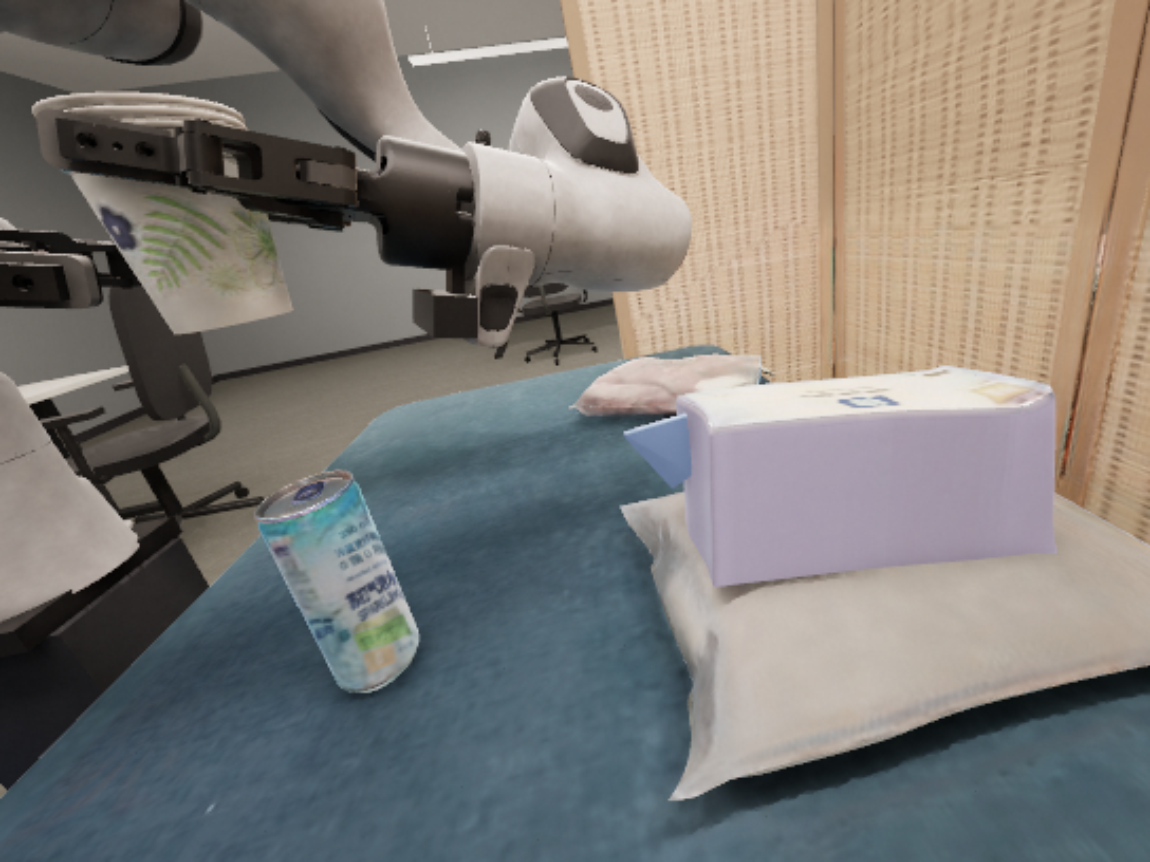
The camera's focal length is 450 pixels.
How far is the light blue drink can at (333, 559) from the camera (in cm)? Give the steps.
True size ≈ 15.2 cm
Edges: (295, 481), (394, 680)
Size in the image = √((394 − 295)² + (680 − 481)²) = 222 px
Depth = focal length × true size / size in the image = 450 × 15.2 / 222 = 30.8 cm
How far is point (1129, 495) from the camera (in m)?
0.549
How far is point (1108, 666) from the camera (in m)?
0.226
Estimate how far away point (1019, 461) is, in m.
0.260
